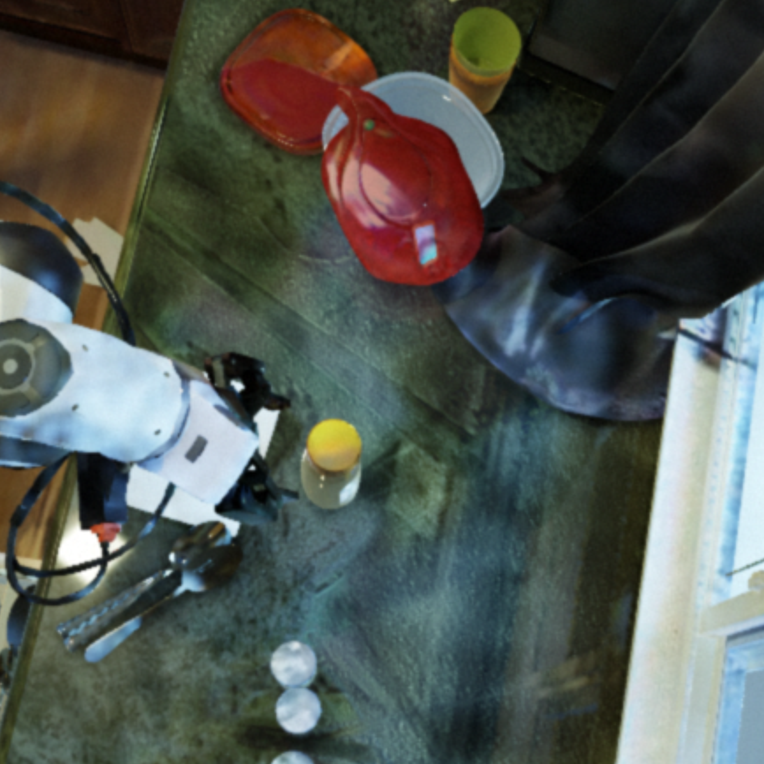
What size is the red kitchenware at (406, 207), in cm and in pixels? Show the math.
Real size ≈ 22.2 cm
Endpoints: (357, 88), (438, 281)
Size in pixels = √((438 − 357)² + (281 − 88)²) = 209 px
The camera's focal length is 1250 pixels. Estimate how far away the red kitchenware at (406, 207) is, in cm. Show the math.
Depth = focal length × real size / size in pixels = 1250 × 22.2 / 209 = 132.8 cm
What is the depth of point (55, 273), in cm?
93.3
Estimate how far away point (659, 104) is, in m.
1.31
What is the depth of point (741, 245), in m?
1.10
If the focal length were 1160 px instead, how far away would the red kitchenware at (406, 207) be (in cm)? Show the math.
Depth = focal length × real size / size in pixels = 1160 × 22.2 / 209 = 123.2 cm
